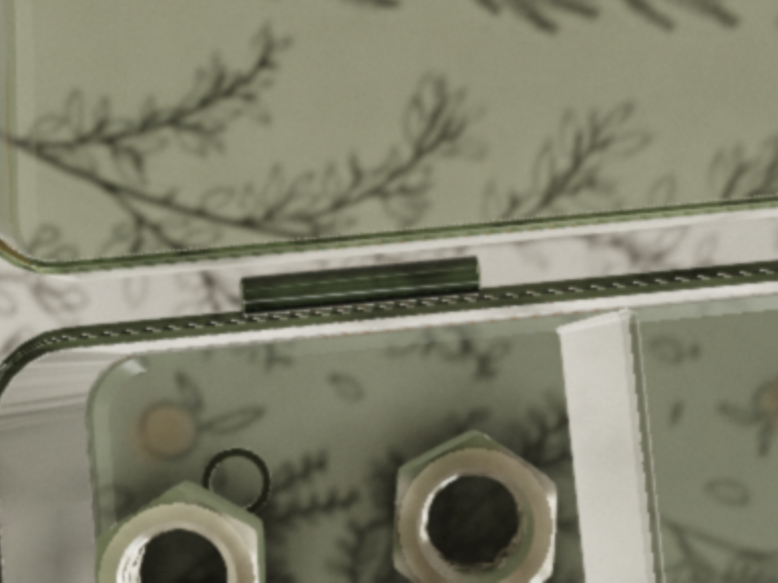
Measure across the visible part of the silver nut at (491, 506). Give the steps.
Actual size ≈ 2.3 cm
Endpoints: (394, 506), (556, 506)
Size in the image = 556 - 394 = 162 px
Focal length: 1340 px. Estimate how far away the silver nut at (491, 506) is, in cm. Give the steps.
Distance = focal length × actual size / size in the image = 1340 × 2.3 / 162 = 19.0 cm
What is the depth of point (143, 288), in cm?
20.7
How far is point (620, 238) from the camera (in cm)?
21.1
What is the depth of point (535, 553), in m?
0.190
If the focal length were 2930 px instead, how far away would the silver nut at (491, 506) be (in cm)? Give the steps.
Distance = focal length × actual size / size in the image = 2930 × 2.3 / 162 = 41.6 cm
